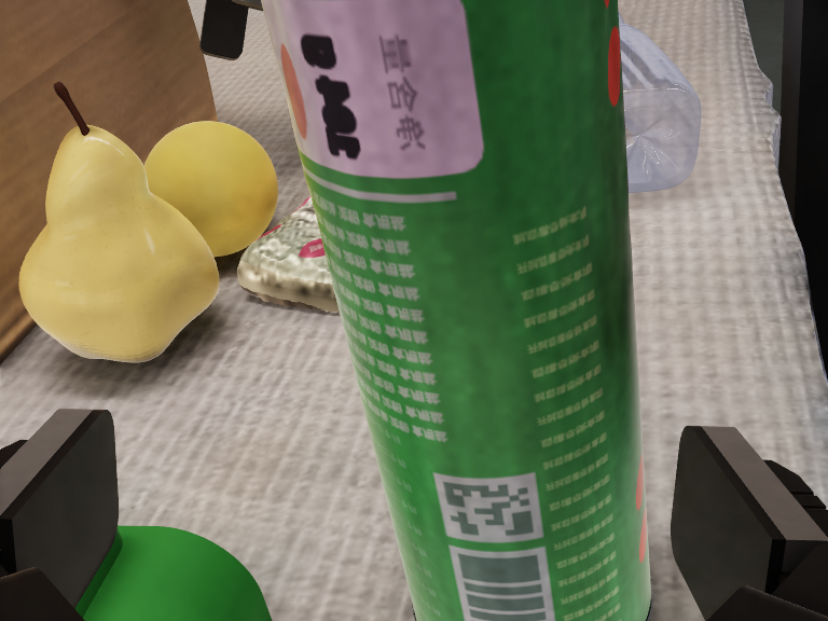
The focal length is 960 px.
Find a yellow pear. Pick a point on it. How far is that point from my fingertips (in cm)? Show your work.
Where the fingertips would meet: at (397, 459), depth ≈ 15.2 cm
Yellow pear: at (82, 263), depth ≈ 36.7 cm
Forward = object depth - fingertip depth = 36.7 - 15.2 = 21.5 cm
Right of the fingertips ≈ -12.4 cm
Down from the fingertips ≈ -4.2 cm
Straight-line distance = √(forward² + right² + down²) = √(21.5² + (-12.4)² + (-4.2)²) = 25.2 cm
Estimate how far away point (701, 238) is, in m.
0.410
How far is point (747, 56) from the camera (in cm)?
58.1
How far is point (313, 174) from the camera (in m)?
0.183
